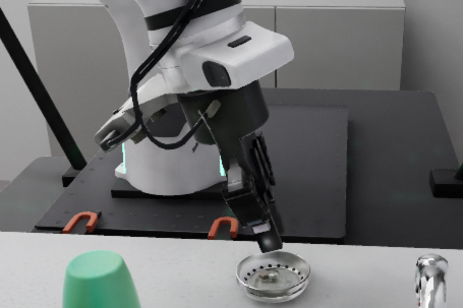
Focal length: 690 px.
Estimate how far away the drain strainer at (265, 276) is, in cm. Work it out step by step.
Actual size ≈ 7.5 cm
Endpoints: (236, 276), (310, 276)
Apparent size = 310 - 236 = 74 px
Distance from the camera = focal length × actual size / apparent size = 690 × 7.5 / 74 = 69.9 cm
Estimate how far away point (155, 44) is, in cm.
59.8
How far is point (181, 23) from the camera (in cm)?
56.6
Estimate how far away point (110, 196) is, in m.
1.01
